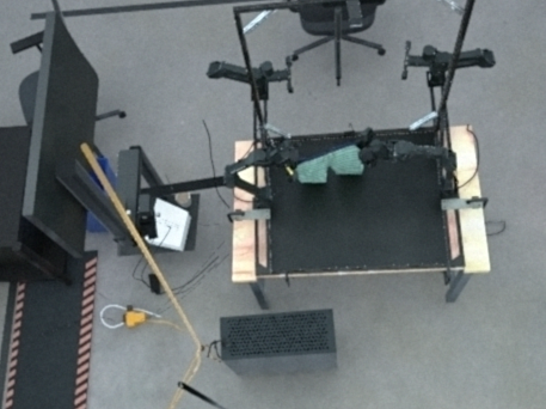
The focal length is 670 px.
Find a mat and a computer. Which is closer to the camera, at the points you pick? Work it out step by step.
Mat: at (73, 301), depth ≈ 430.7 cm
Computer: at (273, 333), depth ≈ 348.6 cm
Comparison: 348.6 < 430.7
Closer to the camera: computer
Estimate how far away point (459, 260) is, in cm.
318.0
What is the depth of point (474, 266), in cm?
318.4
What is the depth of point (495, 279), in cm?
396.9
